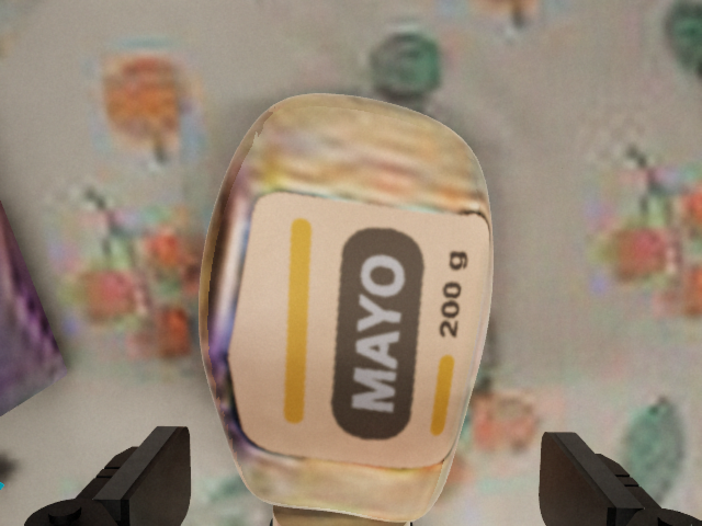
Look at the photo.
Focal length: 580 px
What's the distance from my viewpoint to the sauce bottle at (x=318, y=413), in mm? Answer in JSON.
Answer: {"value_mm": 151}
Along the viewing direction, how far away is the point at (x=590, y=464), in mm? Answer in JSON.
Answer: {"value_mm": 120}
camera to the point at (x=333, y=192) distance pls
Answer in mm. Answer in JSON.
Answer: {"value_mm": 145}
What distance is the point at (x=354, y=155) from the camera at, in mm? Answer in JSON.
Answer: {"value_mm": 145}
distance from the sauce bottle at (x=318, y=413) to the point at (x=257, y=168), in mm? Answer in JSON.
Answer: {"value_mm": 65}
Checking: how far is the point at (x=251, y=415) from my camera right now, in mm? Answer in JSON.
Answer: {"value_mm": 153}
